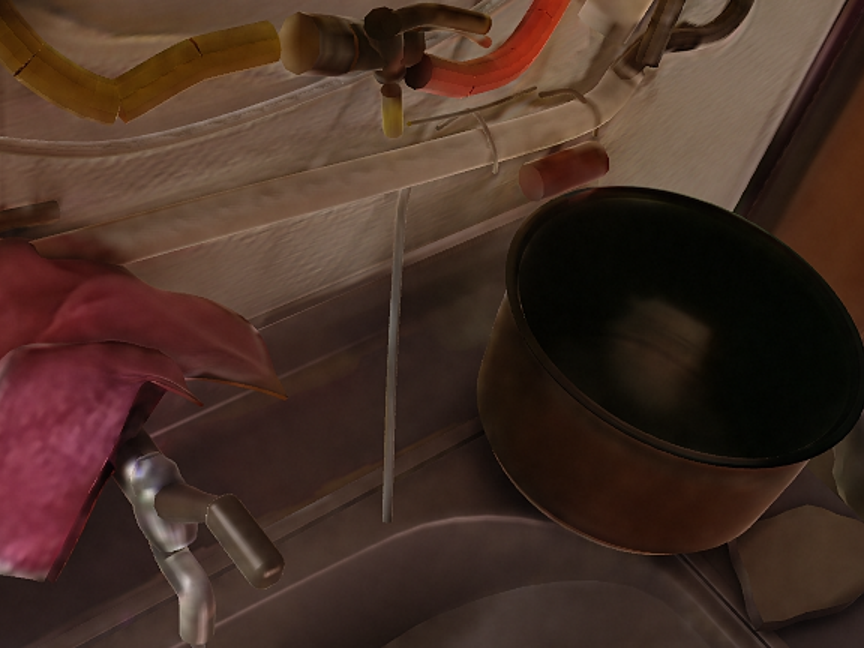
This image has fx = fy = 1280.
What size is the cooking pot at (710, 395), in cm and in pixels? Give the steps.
Physical span ≈ 22.4 cm
Edges: (517, 231), (779, 493)
Apparent span = √((779 − 517)² + (493 − 231)²) = 371 px
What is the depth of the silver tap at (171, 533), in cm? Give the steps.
Physical span ≈ 9.0 cm
Edges: (131, 438), (214, 631)
Apparent span = √((214 − 131)² + (631 − 438)²) = 210 px
Depth = focal length × physical span / apparent span = 1280 × 9.0 / 210 = 54.9 cm
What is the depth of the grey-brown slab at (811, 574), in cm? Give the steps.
Physical span ≈ 7.6 cm
Edges: (791, 510), (824, 615)
Apparent span = √((824 − 791)² + (615 − 510)²) = 110 px
Depth = focal length × physical span / apparent span = 1280 × 7.6 / 110 = 88.4 cm
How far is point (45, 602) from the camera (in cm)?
71.1
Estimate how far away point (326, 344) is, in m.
0.864
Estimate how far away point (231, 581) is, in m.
0.750
